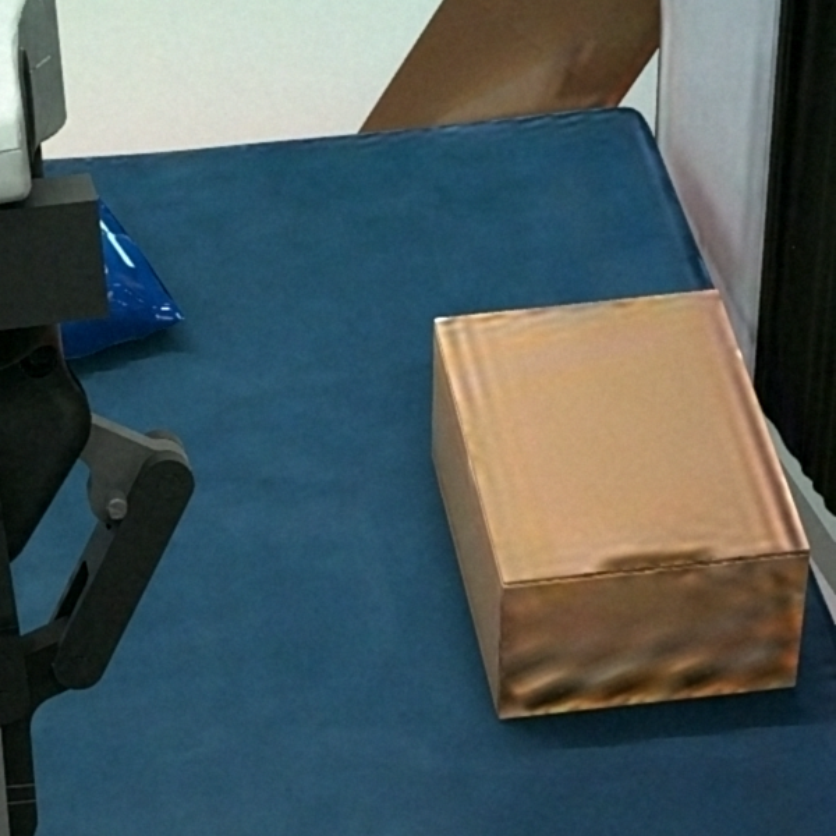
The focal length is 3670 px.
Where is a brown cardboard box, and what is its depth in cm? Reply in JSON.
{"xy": [656, 574], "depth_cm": 102.8}
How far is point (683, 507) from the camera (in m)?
1.043
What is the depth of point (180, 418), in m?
1.164
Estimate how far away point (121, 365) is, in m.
1.184
